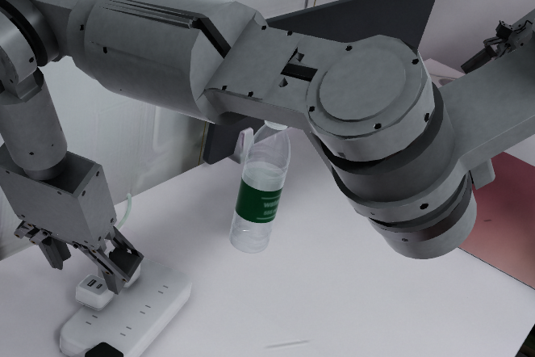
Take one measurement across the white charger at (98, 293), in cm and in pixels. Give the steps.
Real size ≈ 4.4 cm
Edge pixels: (77, 284), (111, 299)
Size in pixels = sqrt((111 - 77)^2 + (299 - 284)^2) = 37 px
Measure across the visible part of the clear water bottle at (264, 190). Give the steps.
Real size ≈ 6.0 cm
Edge pixels: (239, 184), (281, 194)
Size in pixels = sqrt((281 - 239)^2 + (194 - 184)^2) = 43 px
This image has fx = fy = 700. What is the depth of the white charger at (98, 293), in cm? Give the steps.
Depth = focal length * real size / size in pixels = 700 * 4.4 / 37 = 83.2 cm
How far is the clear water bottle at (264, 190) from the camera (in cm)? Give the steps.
Depth = focal length * real size / size in pixels = 700 * 6.0 / 43 = 97.7 cm
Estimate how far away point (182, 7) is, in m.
0.40
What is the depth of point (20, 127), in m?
0.54
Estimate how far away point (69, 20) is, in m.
0.45
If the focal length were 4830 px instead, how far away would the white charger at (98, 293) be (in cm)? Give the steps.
Depth = focal length * real size / size in pixels = 4830 * 4.4 / 37 = 574.4 cm
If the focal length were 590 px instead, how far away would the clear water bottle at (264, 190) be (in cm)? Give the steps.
Depth = focal length * real size / size in pixels = 590 * 6.0 / 43 = 82.3 cm
